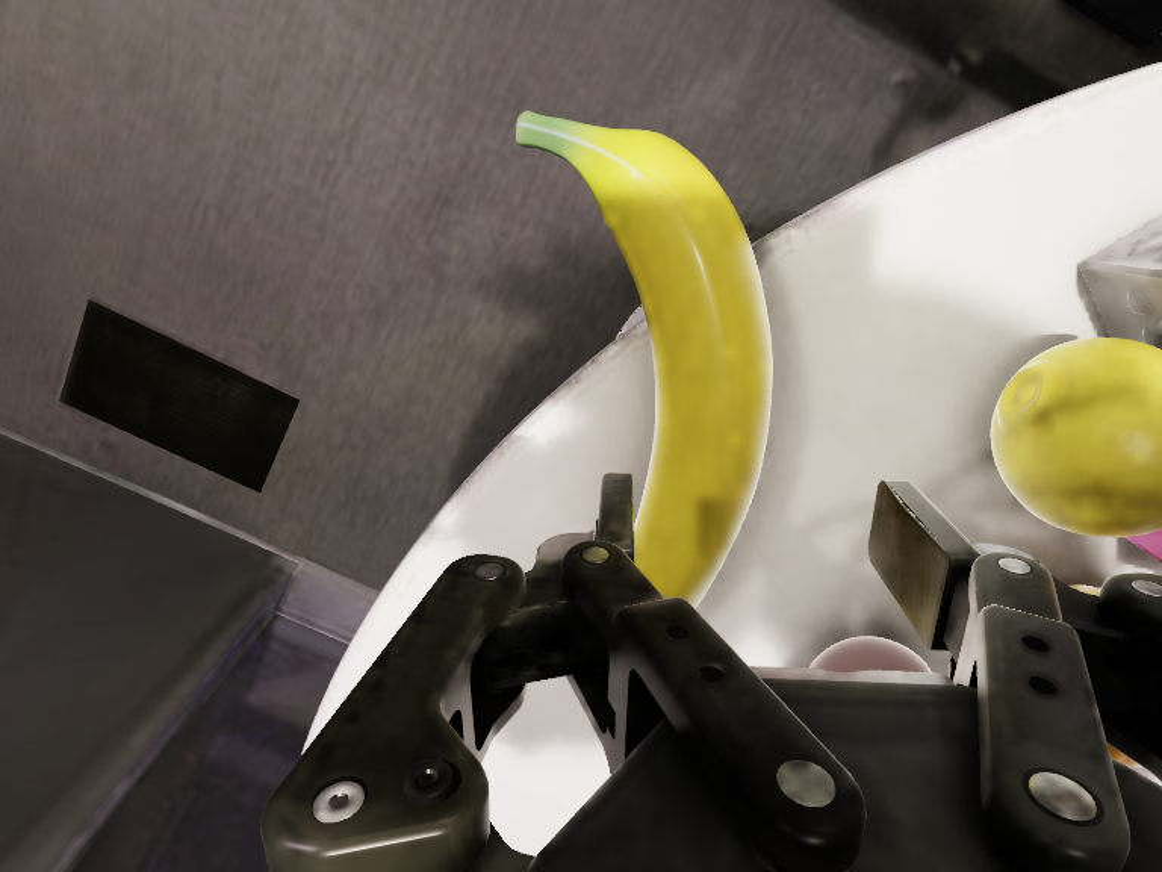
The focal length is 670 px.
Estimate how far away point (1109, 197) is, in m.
0.21
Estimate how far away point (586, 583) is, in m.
0.11
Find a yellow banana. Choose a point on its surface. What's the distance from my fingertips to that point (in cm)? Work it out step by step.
Where the fingertips would meet: pixel (746, 509), depth ≈ 17.0 cm
Yellow banana: pixel (716, 423), depth ≈ 19.4 cm
Ahead = object depth - fingertip depth = 19.4 - 17.0 = 2.4 cm
Right of the fingertips ≈ -0.3 cm
Down from the fingertips ≈ -2.2 cm
Straight-line distance = √(ahead² + right² + down²) = √(2.4² + (-0.3)² + (-2.2)²) = 3.3 cm
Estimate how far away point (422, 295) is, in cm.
128.6
